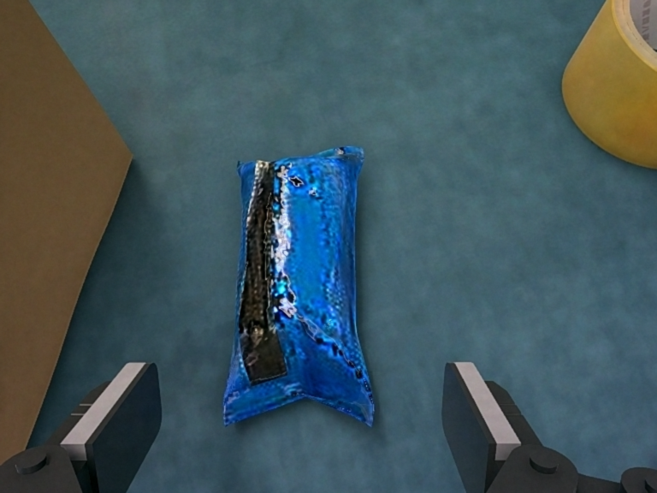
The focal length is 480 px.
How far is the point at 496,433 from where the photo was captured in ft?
0.33

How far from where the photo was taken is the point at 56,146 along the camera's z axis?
18.2cm

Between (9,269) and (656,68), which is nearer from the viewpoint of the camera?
(9,269)

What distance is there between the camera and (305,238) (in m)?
0.19

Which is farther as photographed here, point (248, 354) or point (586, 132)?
point (586, 132)

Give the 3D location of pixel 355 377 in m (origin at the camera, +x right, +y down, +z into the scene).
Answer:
(0.010, 0.050, 0.182)

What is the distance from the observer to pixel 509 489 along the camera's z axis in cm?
8.4

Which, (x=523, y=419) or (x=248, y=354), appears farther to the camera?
(x=248, y=354)

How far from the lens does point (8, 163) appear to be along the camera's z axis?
162mm

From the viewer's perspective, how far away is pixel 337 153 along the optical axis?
21.9 cm

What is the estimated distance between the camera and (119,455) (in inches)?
4.35

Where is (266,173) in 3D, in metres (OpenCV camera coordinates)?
(-0.026, -0.031, 0.202)

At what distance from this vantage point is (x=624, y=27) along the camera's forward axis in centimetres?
20.8

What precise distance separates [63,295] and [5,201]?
5.3 cm

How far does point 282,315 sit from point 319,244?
0.104 feet

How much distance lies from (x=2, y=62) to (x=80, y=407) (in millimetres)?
114

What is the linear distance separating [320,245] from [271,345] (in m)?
0.04

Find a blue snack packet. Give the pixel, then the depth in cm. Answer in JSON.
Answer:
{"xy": [270, 357], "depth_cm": 18.3}
